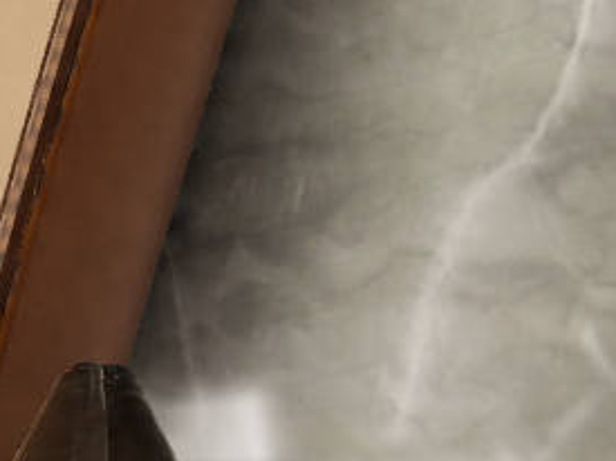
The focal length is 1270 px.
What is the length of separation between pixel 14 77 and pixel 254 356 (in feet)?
0.266

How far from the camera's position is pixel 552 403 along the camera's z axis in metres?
0.215

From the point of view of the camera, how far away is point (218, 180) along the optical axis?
0.223m

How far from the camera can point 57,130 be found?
6.40 inches

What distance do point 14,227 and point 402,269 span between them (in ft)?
0.248

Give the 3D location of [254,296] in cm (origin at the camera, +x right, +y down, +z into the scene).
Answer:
(-1.0, 1.2, 22.4)

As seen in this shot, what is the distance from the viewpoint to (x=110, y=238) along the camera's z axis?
0.194 meters

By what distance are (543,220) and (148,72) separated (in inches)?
2.78

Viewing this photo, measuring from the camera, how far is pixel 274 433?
22.6 cm

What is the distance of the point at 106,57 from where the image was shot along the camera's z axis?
0.551ft

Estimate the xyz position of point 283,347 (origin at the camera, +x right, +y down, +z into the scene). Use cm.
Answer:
(-0.5, 2.0, 22.4)

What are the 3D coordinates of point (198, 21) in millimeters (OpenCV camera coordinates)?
(-17, -33, 199)

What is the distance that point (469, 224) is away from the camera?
0.215 metres

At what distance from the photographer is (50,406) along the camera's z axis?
0.123m

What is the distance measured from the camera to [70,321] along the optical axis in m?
0.189
